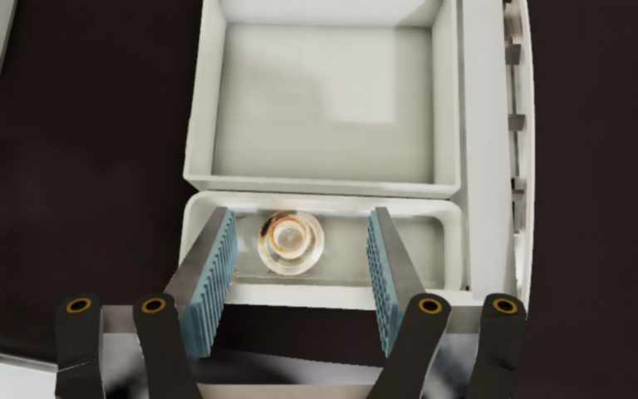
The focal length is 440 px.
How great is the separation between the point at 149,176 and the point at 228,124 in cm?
5.1

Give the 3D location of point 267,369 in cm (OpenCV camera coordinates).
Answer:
(-2.6, 8.7, 22.6)

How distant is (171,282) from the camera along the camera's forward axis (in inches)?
5.41

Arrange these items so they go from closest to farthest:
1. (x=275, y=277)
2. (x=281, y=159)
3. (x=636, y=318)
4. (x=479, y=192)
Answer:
(x=479, y=192)
(x=275, y=277)
(x=281, y=159)
(x=636, y=318)

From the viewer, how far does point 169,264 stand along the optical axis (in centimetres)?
22.9

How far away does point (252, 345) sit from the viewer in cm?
22.7

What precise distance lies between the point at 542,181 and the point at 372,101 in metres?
0.119

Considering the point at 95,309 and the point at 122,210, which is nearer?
the point at 95,309

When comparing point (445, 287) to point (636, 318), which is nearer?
point (445, 287)

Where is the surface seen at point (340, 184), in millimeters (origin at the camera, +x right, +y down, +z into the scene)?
(9, -6, 192)

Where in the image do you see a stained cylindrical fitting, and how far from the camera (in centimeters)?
[294,250], 19.3 centimeters

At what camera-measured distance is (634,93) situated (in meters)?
0.294

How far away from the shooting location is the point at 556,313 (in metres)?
0.255

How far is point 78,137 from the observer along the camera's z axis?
0.235 m

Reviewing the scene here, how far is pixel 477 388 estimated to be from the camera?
0.317 feet

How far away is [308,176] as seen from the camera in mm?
232

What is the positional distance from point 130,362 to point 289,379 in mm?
123

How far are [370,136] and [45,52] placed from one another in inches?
7.17
